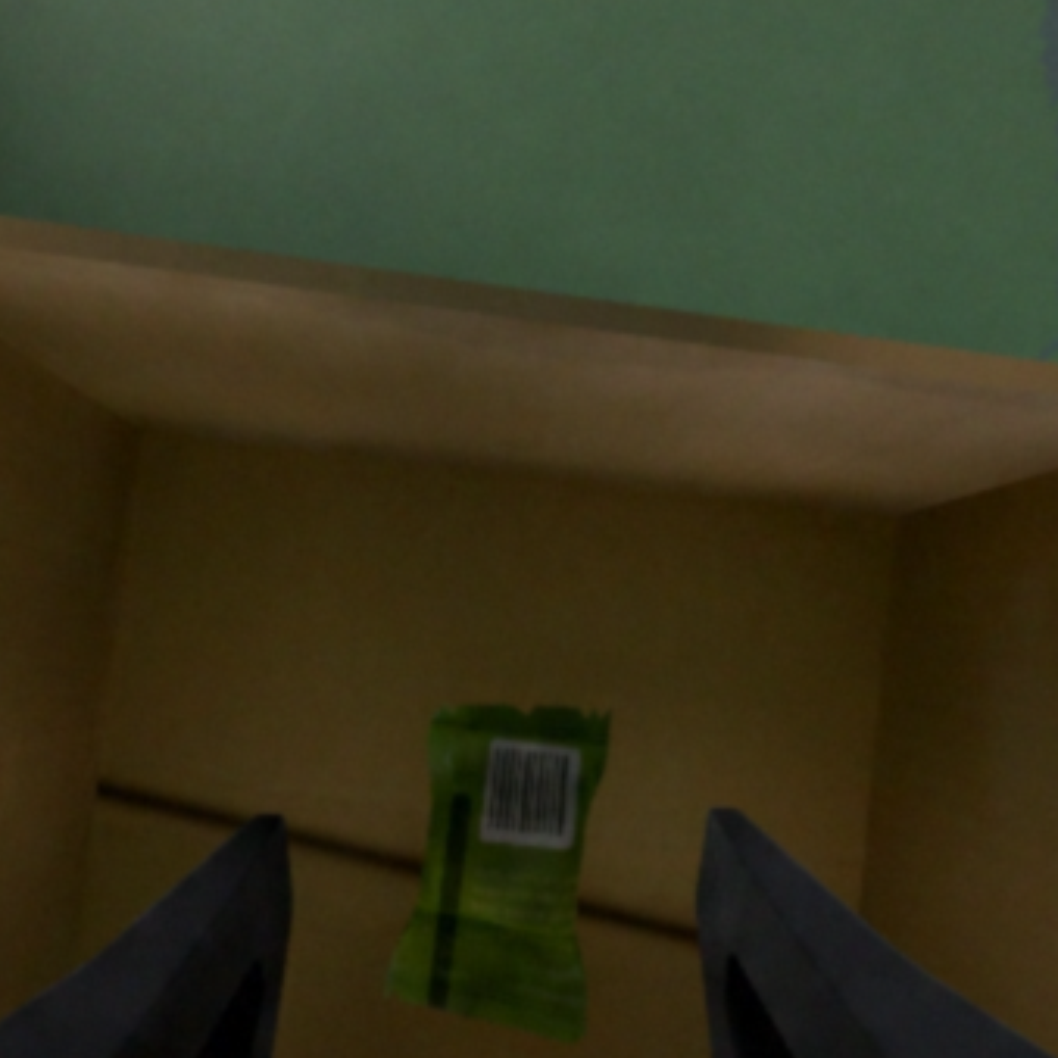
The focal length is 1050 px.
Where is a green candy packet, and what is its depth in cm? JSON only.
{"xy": [482, 934], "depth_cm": 18.4}
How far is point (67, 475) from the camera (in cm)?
16.2
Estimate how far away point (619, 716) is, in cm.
19.4
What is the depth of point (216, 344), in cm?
12.6
